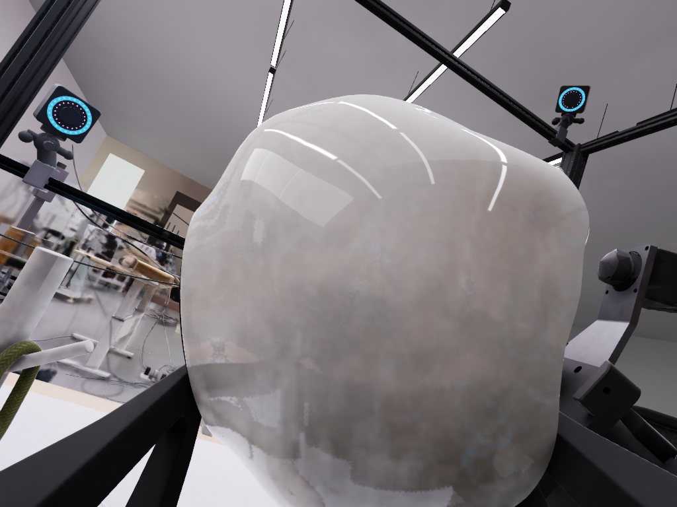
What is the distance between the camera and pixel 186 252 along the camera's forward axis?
92mm

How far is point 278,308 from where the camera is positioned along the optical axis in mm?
63

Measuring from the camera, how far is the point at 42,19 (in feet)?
3.72

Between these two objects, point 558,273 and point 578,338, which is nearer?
point 558,273

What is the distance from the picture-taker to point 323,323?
60 millimetres

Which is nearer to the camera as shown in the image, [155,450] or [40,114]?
[155,450]

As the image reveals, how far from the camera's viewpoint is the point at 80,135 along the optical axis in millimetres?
1150

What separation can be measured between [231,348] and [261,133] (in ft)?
0.17

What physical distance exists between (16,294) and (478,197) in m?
0.25

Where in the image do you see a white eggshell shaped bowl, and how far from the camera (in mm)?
[319, 346], 60 mm

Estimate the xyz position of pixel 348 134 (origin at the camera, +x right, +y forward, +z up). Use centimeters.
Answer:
(0.2, 7.5, 2.5)

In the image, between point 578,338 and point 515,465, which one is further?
point 578,338

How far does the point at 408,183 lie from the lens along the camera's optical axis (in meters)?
0.07

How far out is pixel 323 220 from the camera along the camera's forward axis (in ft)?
0.21

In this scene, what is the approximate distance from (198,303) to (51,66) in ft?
5.11

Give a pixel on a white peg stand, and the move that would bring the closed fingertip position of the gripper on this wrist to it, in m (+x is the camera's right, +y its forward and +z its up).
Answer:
(30, 298), offset (-0.175, 0.099, 0.012)

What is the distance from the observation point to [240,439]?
0.08m

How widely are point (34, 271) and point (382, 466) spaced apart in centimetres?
23.4

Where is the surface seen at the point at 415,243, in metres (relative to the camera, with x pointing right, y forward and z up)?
(0.013, 0.061, 0.002)
